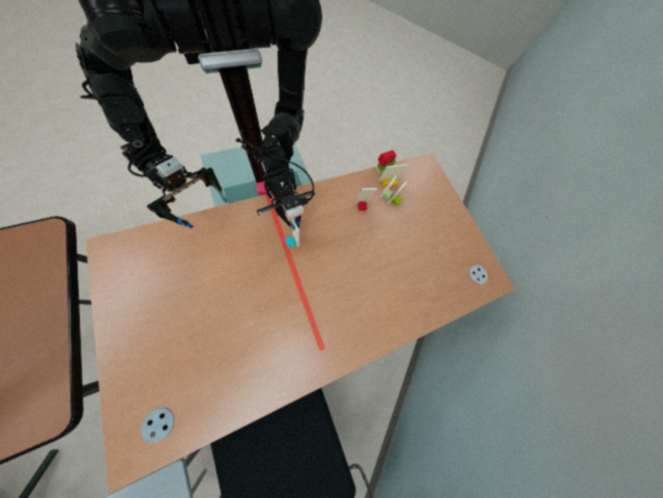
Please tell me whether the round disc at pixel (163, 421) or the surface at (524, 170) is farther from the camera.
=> surface at (524, 170)
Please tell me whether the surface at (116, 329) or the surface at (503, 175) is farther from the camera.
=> surface at (503, 175)
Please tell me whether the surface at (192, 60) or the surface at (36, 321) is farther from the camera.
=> surface at (36, 321)
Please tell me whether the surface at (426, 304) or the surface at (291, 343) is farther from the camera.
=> surface at (426, 304)
